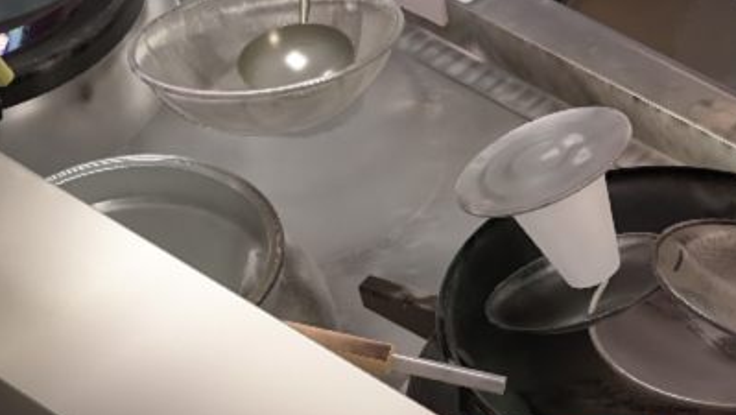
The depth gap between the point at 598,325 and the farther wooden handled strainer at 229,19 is 62 cm.
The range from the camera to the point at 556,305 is 382 cm.
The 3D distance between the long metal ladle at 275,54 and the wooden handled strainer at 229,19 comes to 8 cm.
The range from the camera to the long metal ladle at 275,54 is 436 cm.
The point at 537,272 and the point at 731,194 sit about 21 cm from each other.
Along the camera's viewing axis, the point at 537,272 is 386 cm out.
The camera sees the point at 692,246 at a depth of 379 cm.
